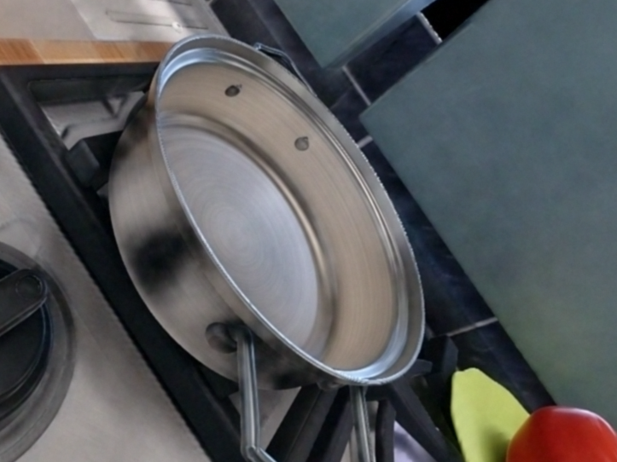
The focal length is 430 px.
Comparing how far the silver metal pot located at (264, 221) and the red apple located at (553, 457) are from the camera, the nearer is the silver metal pot.
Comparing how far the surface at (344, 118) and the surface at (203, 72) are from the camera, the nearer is the surface at (203, 72).
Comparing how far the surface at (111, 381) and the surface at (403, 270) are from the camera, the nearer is the surface at (111, 381).
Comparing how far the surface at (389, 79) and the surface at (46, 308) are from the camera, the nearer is the surface at (46, 308).
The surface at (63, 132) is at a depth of 115 millimeters.
